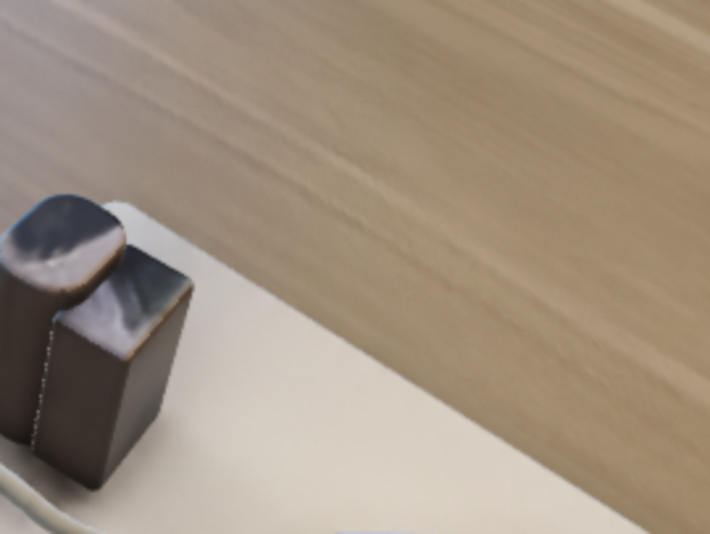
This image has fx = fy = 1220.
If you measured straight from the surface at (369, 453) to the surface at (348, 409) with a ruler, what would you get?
12 mm.
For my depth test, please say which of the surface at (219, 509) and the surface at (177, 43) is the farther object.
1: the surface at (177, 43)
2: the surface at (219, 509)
1: the surface at (177, 43)
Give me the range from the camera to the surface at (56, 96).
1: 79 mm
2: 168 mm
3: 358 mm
3: 358 mm
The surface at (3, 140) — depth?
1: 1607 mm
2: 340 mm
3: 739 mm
2: 340 mm
